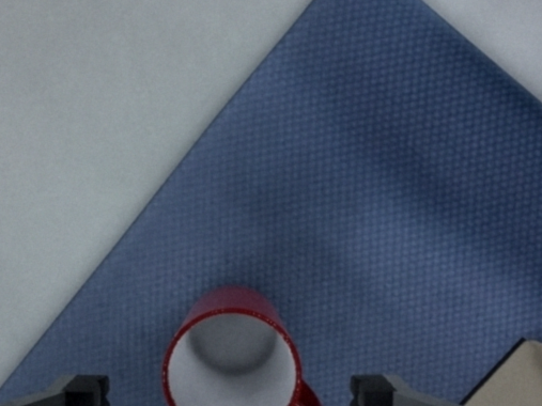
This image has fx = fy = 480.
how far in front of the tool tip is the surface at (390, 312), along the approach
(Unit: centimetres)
Something like 17.1 cm.
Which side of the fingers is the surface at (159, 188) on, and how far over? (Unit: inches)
From here, 2.0 in left.
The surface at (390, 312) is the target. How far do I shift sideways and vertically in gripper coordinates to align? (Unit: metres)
Shift 0.109 m right and 0.011 m down.
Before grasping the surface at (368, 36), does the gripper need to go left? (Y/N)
N
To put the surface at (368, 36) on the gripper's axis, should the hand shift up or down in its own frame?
You'd move up.
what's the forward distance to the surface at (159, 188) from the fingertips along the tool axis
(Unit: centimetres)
17.6 cm along the approach axis.
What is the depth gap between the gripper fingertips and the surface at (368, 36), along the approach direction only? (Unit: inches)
6.8 in.
